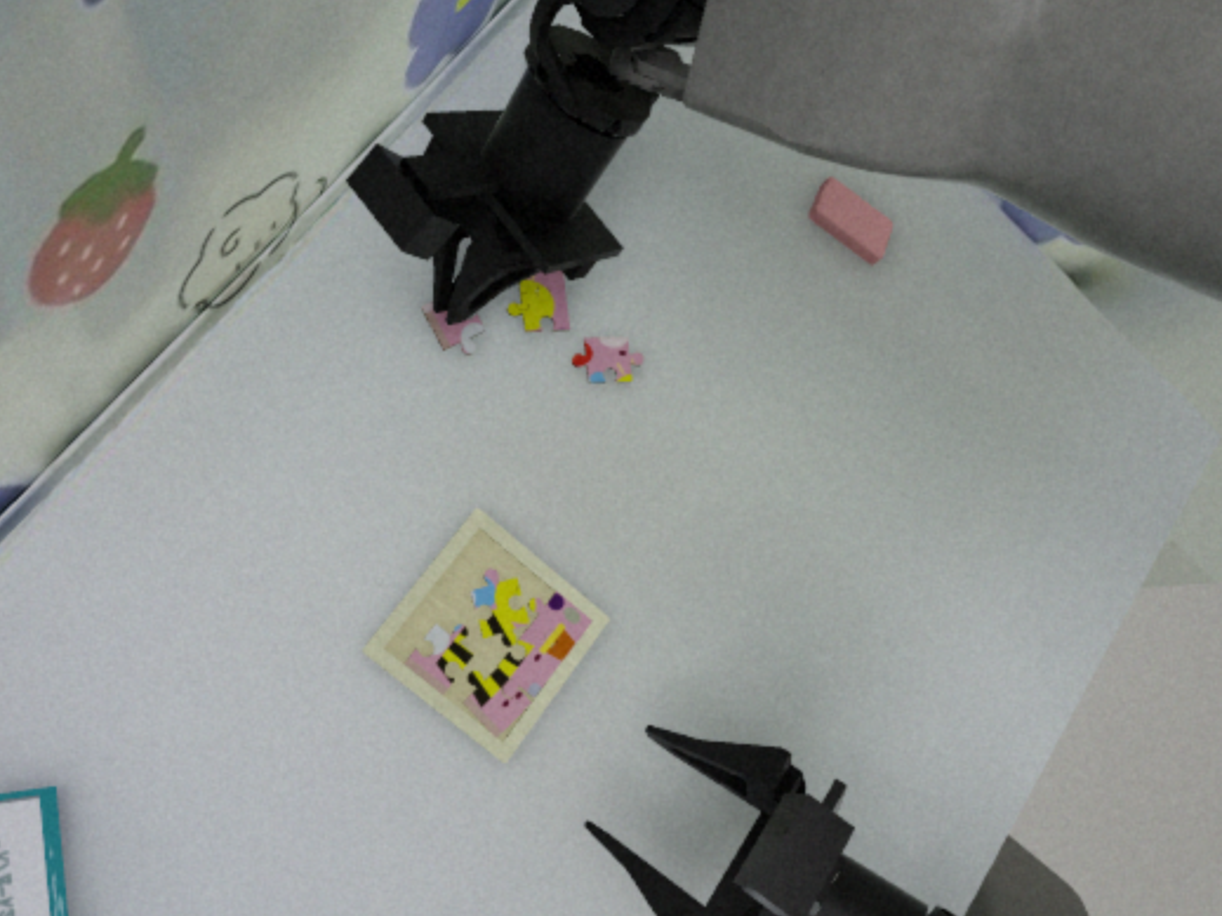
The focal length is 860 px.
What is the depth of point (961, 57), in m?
0.28
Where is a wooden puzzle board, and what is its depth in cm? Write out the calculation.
Pixel: (443, 592)
Opposite edges: (433, 706), (546, 565)
Size in the image = sqrt((546 - 433)^2 + (706 - 565)^2) = 181 px
Physical size ≈ 10.7 cm
Distance from the camera = focal length * physical size / size in the image = 860 * 10.7 / 181 = 50.8 cm
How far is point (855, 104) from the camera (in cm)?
30.1
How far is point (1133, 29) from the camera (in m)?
0.25
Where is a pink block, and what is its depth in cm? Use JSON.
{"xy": [855, 220], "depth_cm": 60.2}
